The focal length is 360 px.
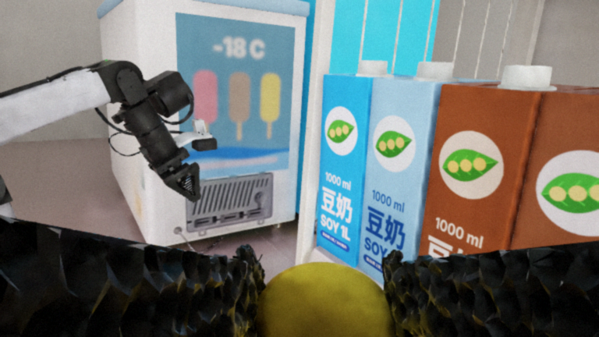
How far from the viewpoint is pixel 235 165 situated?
1.321m

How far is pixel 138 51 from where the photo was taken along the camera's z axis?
3.499 ft

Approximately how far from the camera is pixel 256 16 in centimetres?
122.2

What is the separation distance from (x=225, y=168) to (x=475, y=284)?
4.238 feet

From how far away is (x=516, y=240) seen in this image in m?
0.229

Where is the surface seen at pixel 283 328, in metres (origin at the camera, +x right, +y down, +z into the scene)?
(-0.003, 0.032, 0.073)

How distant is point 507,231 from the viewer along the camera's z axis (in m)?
0.230

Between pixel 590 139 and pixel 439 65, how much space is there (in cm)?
11.0

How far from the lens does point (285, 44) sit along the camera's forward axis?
4.280 ft

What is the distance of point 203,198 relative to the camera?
1277 millimetres

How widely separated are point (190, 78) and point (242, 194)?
0.453 meters

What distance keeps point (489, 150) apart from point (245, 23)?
1123 mm

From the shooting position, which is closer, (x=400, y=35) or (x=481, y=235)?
(x=481, y=235)

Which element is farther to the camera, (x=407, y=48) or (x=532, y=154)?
(x=407, y=48)

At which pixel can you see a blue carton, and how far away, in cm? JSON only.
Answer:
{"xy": [345, 129], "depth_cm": 33.9}

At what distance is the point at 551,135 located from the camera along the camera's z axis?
0.204 meters

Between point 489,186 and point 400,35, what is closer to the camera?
point 489,186

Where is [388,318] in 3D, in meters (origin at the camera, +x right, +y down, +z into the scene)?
(0.018, 0.031, 0.075)
